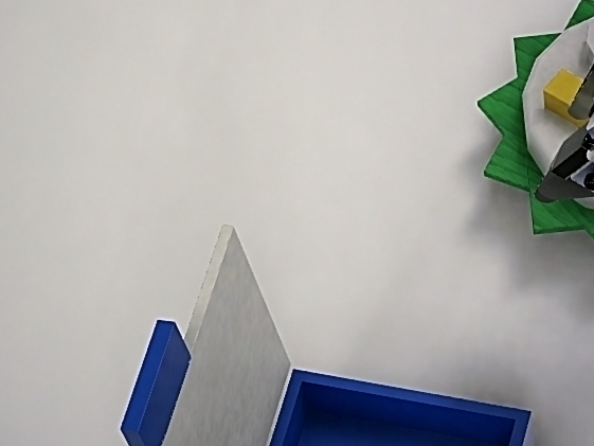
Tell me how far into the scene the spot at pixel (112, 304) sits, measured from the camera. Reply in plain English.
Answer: Depth: 980 mm.
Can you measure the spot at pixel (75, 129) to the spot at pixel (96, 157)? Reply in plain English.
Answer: 15 mm
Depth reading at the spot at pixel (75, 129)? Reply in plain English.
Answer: The depth is 1022 mm.
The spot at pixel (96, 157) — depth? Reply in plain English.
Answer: About 1014 mm from the camera.
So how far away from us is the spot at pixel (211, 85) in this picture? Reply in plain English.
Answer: Roughly 1025 mm from the viewpoint.
